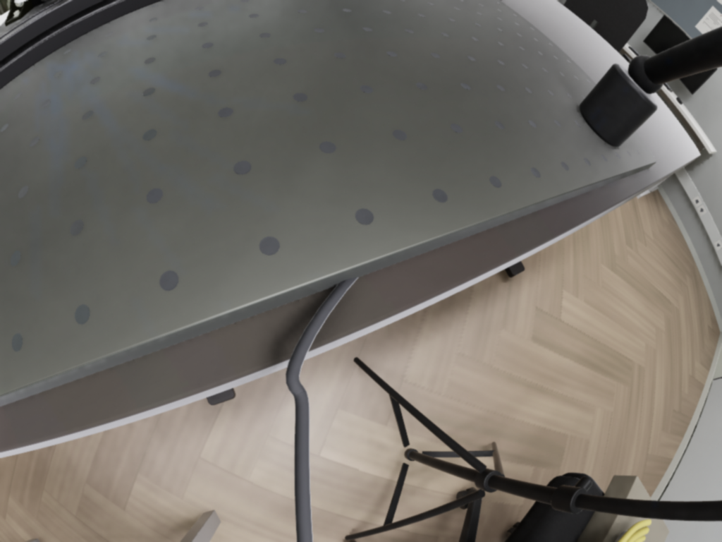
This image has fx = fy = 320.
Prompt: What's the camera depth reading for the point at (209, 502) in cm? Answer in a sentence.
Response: The estimated depth of the point at (209, 502) from the camera is 61.4 centimeters.

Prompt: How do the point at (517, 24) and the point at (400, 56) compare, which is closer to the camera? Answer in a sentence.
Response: Out of the point at (517, 24) and the point at (400, 56), closest to the camera is the point at (400, 56).

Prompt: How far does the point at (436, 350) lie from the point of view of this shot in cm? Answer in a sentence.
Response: The range from the camera to the point at (436, 350) is 92.4 centimeters.

